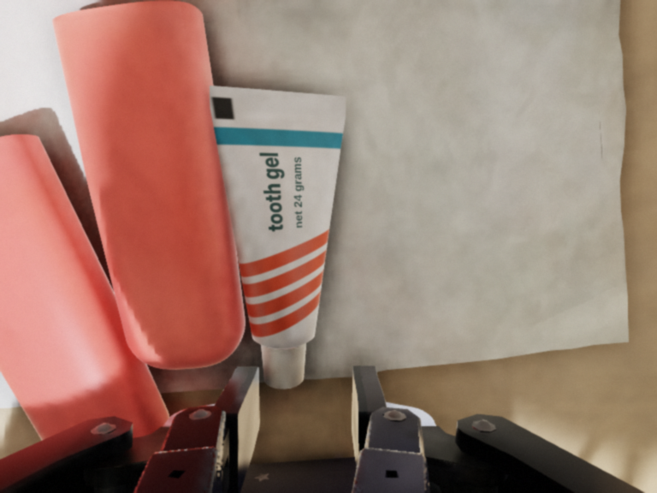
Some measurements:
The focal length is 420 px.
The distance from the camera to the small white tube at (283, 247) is 5.0 inches.
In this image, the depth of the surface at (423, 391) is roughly 6.2 inches.
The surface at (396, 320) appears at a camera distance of 5.9 inches.
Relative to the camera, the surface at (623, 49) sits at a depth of 5.3 inches.
